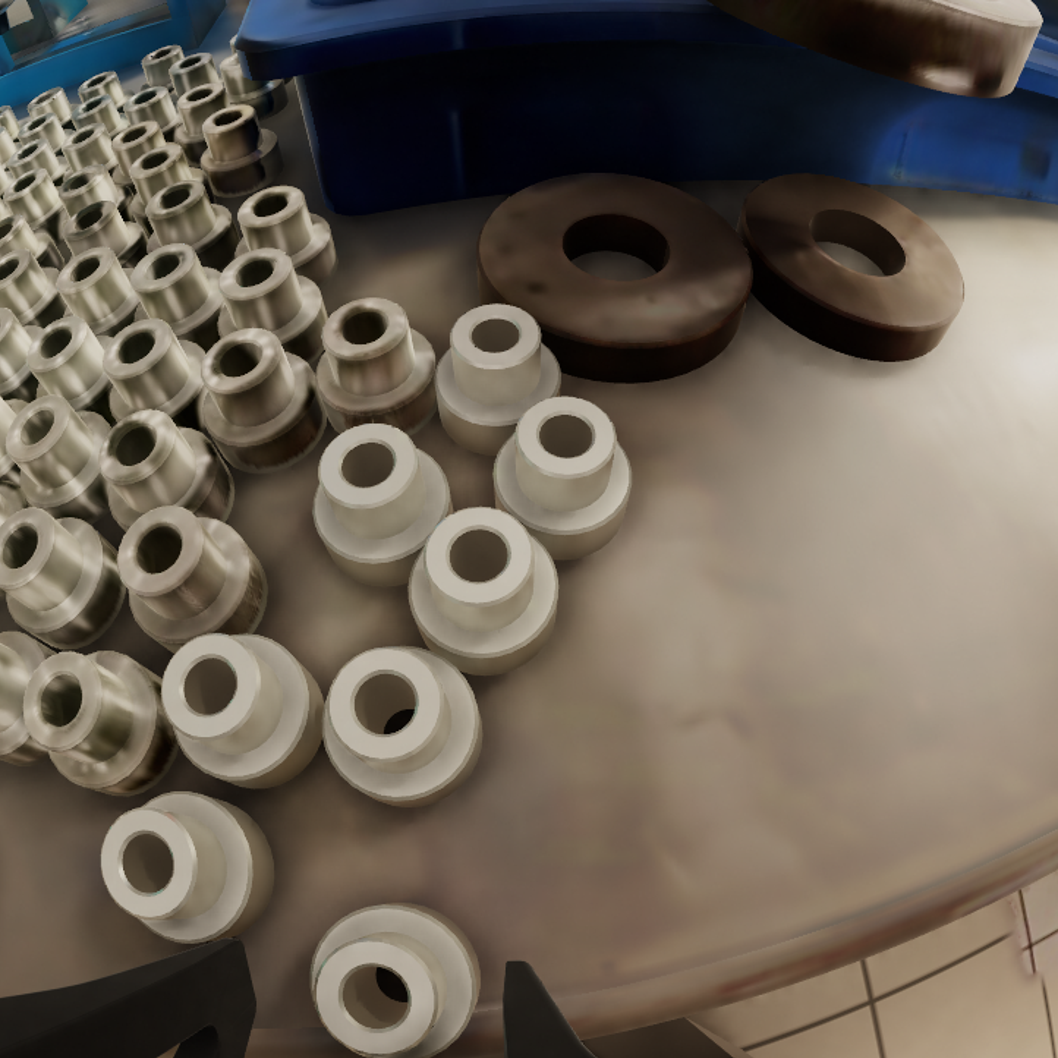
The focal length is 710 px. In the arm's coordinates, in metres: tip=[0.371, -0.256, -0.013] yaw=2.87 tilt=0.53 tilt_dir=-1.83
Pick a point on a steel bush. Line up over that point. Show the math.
Steel bush: at (255, 156)
Where the gripper would land: (407, 963)
Offset right in the image: about -0.072 m
Offset up in the image: about 0.232 m
Image right, in the arm's axes = (cos(yaw), sin(yaw)) = (cos(2.87), sin(2.87)) = (-0.963, 0.268)
Image up, in the arm's axes = (-sin(yaw), cos(yaw)) = (-0.268, -0.963)
Move = offset right * image right + offset up * image up = -0.072 * (-0.963, 0.268) + 0.232 * (-0.268, -0.963) = (0.007, -0.243) m
New position = tip + move = (0.371, -0.256) + (0.007, -0.243) = (0.378, -0.499) m
Distance to move = sqrt(0.007^2 + (-0.243)^2) = 0.243 m
Lined up to begin with (within 0.02 m)? 0.243 >= 0.02, so no
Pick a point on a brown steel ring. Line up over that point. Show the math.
Brown steel ring: at (819, 308)
Where the gripper would land: (407, 963)
Offset right in the image: about 0.101 m
Offset up in the image: about 0.153 m
Image right, in the arm's axes = (cos(yaw), sin(yaw)) = (cos(2.87), sin(2.87)) = (-0.963, 0.268)
Image up, in the arm's axes = (-sin(yaw), cos(yaw)) = (-0.268, -0.963)
Move = offset right * image right + offset up * image up = 0.101 * (-0.963, 0.268) + 0.153 * (-0.268, -0.963) = (-0.138, -0.120) m
New position = tip + move = (0.371, -0.256) + (-0.138, -0.120) = (0.233, -0.376) m
Distance to move = sqrt((-0.138)^2 + (-0.120)^2) = 0.183 m
Lined up to begin with (within 0.02 m)? 0.183 >= 0.02, so no
